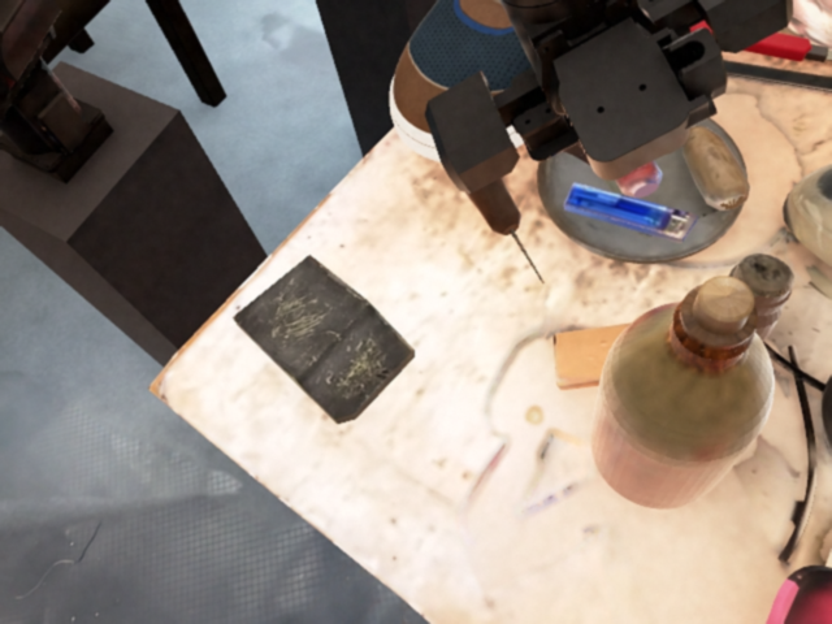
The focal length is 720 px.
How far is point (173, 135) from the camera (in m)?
0.594
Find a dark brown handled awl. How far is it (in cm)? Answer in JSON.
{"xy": [497, 215], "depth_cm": 47.5}
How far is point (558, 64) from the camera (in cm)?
33.7
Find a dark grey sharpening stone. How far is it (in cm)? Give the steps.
Location: (291, 311)
Opposite edges: (287, 374), (364, 297)
Span in pixels = √((364 − 287)² + (374 − 297)²) = 109 px
True span ≈ 7.0 cm
Depth = focal length × true span ÷ span in pixels = 720 × 7.0 ÷ 109 = 46.2 cm
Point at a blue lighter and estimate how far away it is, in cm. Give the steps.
Location: (655, 215)
Opposite edges: (568, 196), (691, 229)
Span in pixels = √((691 − 568)² + (229 − 196)²) = 127 px
True span ≈ 8.0 cm
Depth = focal length × true span ÷ span in pixels = 720 × 8.0 ÷ 127 = 45.4 cm
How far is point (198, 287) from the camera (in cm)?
70.6
